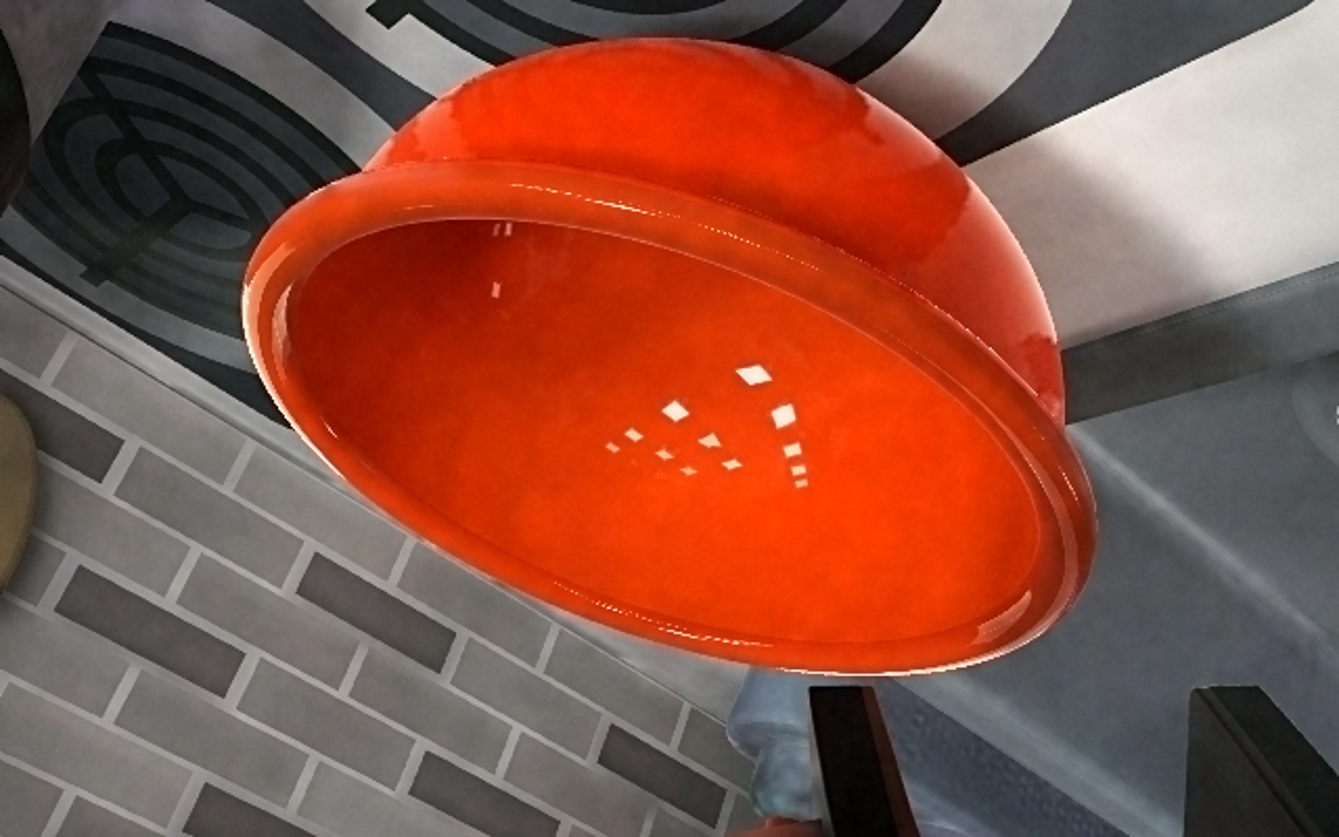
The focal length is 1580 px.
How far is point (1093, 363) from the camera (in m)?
0.233
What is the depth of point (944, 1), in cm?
18.7
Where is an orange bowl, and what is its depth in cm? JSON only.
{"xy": [653, 327], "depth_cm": 24.5}
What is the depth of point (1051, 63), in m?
0.190
